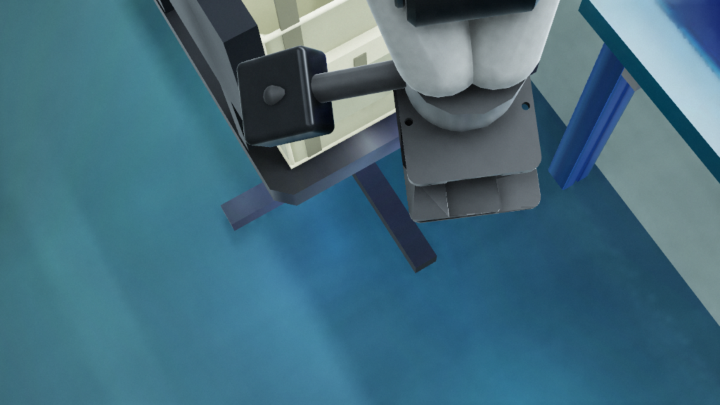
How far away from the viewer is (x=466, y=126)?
1.321ft

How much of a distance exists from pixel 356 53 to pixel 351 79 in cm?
42.6

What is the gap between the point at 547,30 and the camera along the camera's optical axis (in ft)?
1.136

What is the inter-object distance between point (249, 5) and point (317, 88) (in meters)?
0.498

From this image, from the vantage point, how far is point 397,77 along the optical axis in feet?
1.296

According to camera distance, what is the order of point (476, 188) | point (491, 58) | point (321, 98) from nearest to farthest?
point (491, 58) → point (321, 98) → point (476, 188)

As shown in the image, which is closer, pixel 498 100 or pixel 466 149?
pixel 498 100

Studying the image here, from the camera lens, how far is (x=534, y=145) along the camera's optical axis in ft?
1.356

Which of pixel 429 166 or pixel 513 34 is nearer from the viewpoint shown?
pixel 513 34

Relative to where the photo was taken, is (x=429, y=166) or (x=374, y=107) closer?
(x=429, y=166)

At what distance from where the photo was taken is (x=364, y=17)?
0.794 metres

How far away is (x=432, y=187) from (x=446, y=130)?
0.032m

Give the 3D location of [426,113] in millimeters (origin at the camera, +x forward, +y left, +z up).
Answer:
(400, -31, 41)

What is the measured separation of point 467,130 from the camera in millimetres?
416

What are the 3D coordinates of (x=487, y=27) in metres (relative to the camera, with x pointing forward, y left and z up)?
(0.342, -0.051, 0.070)

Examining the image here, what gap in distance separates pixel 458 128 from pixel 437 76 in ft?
0.196

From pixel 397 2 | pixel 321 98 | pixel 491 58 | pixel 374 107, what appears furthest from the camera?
pixel 374 107

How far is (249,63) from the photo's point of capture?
16.54 inches

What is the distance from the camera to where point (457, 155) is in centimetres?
41.5

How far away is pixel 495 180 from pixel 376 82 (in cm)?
8.4

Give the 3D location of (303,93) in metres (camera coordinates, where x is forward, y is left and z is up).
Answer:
(0.404, 0.027, 0.051)

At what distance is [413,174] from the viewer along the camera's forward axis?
416 mm

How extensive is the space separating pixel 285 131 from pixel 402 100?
5.9cm
